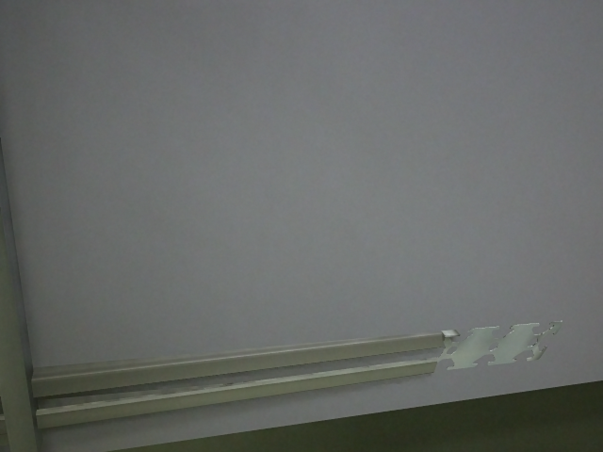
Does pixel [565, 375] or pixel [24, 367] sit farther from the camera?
pixel [565, 375]
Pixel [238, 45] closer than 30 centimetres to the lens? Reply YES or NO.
YES.
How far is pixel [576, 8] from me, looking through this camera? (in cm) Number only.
20.8
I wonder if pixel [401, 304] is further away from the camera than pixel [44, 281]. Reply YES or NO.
YES.
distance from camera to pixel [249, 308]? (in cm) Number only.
23.3
